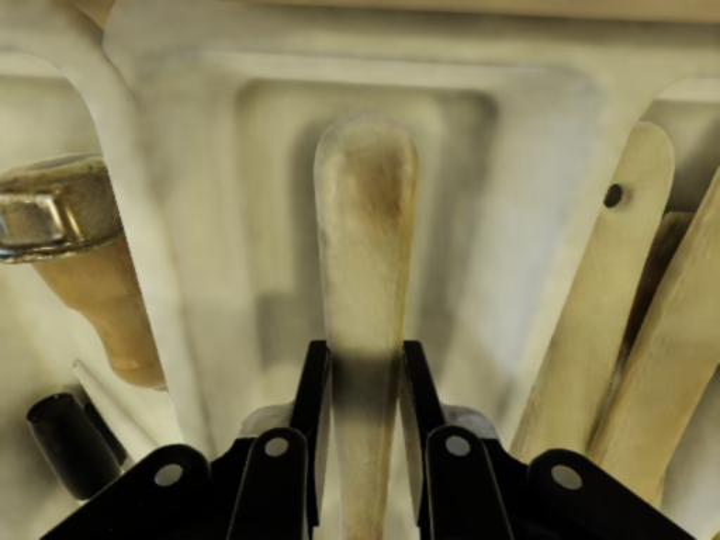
Operator: Given the spot at 411,345 and the white handled small knife at 123,419, return the one closer to the camera.
1) the white handled small knife at 123,419
2) the spot at 411,345
Robot: 2) the spot at 411,345
Operator: Depth estimate for the wooden slotted spoon at 378,198, please.
1) 8.7 cm
2) 5.2 cm
Robot: 1) 8.7 cm
Operator: Which object lies further away from the lens, the spot at 619,234 or the spot at 156,221?
1) the spot at 619,234
2) the spot at 156,221
Robot: 1) the spot at 619,234
Operator: What's the range from the camera to the spot at 619,149?
1) 14.2 cm
2) 9.8 cm
3) 4.7 cm
4) 6.8 cm
Robot: 4) 6.8 cm
Operator: quick q: the spot at 7,466 farther from cam than the spot at 453,473?
1) No
2) Yes
Robot: 2) Yes
Operator: In this picture, how far from the camera is the spot at 398,155?
1) 17.5 cm
2) 4.0 cm
3) 8.4 cm
Robot: 3) 8.4 cm
Operator: Please compute the straight-line distance between the white handled small knife at 123,419 and the wooden slotted spoon at 378,198.
1) 15.8 cm
2) 5.1 cm
3) 9.0 cm
Robot: 1) 15.8 cm
